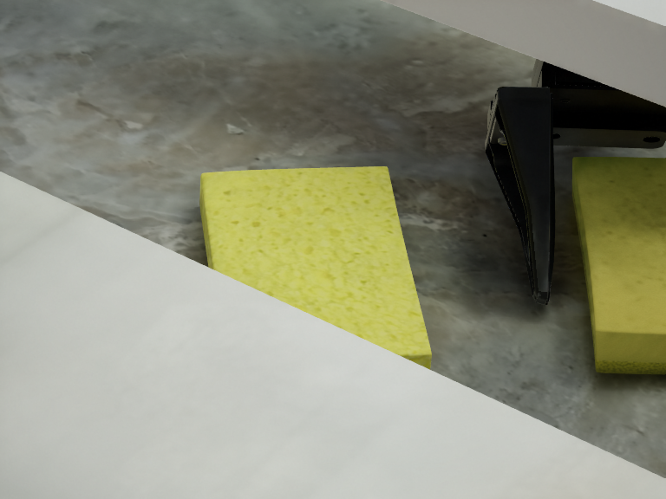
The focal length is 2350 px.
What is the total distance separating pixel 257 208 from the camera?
0.92 m

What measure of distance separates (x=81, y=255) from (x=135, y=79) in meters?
0.23

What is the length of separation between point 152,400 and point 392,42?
0.34 m

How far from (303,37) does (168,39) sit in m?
0.06

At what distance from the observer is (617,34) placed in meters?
0.40

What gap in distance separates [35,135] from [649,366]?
28.3 cm

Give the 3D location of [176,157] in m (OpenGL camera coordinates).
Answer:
(-0.065, 0.038, -0.975)

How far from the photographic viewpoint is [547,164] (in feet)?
2.92

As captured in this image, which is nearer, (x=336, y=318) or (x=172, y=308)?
(x=172, y=308)

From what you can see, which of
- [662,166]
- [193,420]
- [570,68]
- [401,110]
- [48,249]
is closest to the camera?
[570,68]

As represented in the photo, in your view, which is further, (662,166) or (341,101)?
(341,101)

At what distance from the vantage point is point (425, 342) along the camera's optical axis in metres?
0.86

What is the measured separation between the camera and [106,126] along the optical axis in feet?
3.25

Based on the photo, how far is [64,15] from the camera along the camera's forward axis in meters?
1.06

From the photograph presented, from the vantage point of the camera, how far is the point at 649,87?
0.41 meters

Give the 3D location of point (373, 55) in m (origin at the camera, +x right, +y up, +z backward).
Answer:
(0.018, 0.086, -1.042)

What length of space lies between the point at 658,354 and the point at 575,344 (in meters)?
0.04

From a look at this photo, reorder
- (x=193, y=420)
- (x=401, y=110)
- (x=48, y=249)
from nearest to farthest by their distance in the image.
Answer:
(x=193, y=420)
(x=48, y=249)
(x=401, y=110)

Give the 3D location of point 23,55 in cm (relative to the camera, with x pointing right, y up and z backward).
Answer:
(-13.6, 8.6, -103.5)

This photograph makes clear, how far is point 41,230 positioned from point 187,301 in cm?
6.5

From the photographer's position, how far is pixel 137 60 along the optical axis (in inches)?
40.70

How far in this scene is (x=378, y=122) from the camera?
39.36 inches

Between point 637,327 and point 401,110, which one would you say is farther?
point 401,110
